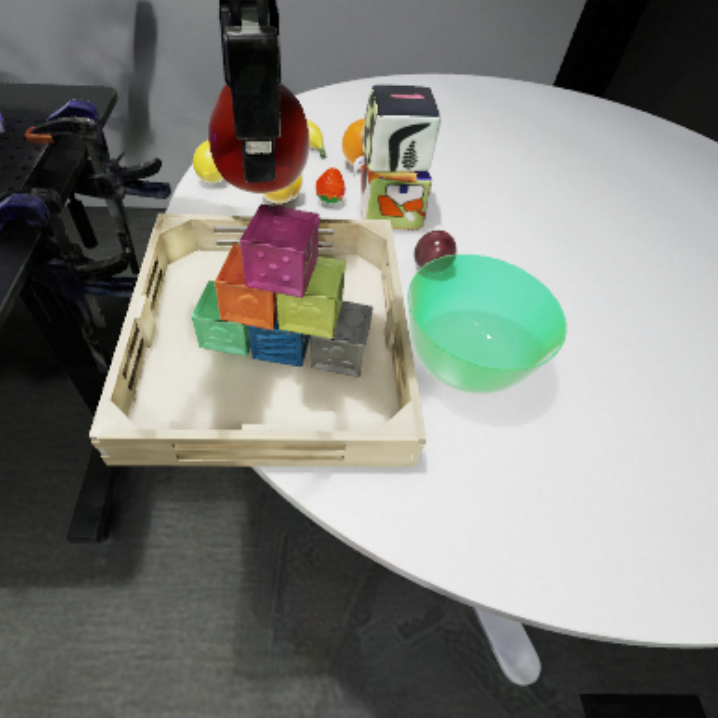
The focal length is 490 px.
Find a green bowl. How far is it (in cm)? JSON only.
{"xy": [505, 335], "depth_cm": 54.4}
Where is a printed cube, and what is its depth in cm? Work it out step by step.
Position in the image: (395, 147)
Opposite edges: (364, 126), (436, 140)
Size in the image = sqrt((436 - 364)^2 + (140 - 126)^2) = 73 px
True size ≈ 8.9 cm
Distance = focal length * true size / size in the image = 490 * 8.9 / 73 = 59.7 cm
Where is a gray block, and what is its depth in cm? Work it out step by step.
Position in the image: (332, 356)
Opposite edges: (333, 371), (346, 301)
Size in the image = sqrt((346 - 333)^2 + (371 - 301)^2) = 71 px
True size ≈ 7.4 cm
Distance = focal length * true size / size in the image = 490 * 7.4 / 71 = 51.1 cm
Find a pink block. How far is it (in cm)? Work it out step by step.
Position in the image: (268, 248)
Opposite edges: (271, 291), (285, 208)
Size in the image = sqrt((285 - 271)^2 + (291 - 208)^2) = 84 px
True size ≈ 7.3 cm
Distance = focal length * true size / size in the image = 490 * 7.3 / 84 = 42.6 cm
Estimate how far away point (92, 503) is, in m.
1.044
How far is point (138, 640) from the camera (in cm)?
99.2
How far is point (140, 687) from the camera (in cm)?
94.4
